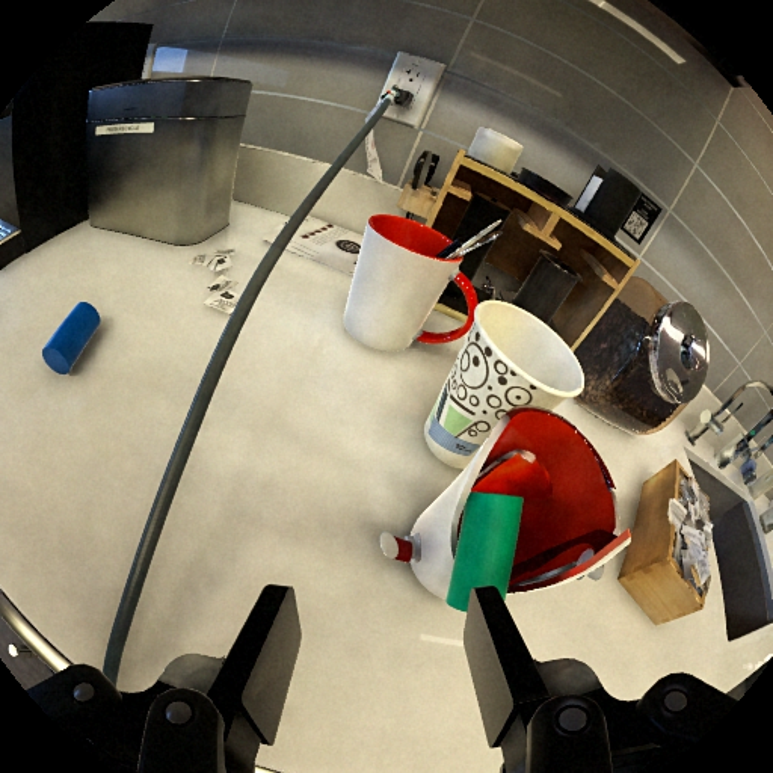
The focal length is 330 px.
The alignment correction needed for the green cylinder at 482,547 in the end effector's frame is 1.8 in to the right and 0.7 in down.
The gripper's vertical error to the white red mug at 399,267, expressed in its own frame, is 5.6 in up.
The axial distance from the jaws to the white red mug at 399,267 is 7.3 in.
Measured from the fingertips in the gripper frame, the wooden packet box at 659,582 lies 9.9 in to the right, 5.0 in down and 4.2 in forward.
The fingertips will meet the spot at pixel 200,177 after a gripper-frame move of 8.5 in to the left, 11.5 in up and 9.1 in forward.
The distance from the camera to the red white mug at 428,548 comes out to 6.7 in.
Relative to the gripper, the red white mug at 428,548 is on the right.
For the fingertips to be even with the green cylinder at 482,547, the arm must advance 2.4 in.
